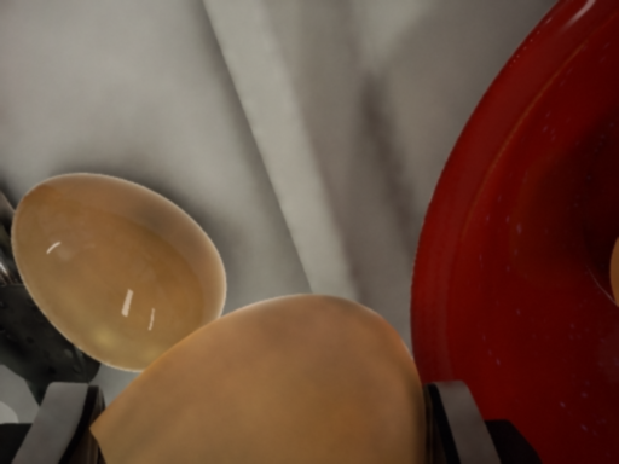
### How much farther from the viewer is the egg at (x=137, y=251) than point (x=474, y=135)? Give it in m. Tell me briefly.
0.059 metres.

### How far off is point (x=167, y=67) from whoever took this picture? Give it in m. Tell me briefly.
Looks like 0.161 metres.

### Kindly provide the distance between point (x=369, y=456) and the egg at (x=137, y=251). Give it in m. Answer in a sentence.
I'd say 0.096 metres.

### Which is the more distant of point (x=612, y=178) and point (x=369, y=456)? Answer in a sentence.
Point (x=612, y=178) is deeper.

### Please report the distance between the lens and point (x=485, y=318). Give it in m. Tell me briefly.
Somewhere near 0.135 metres.

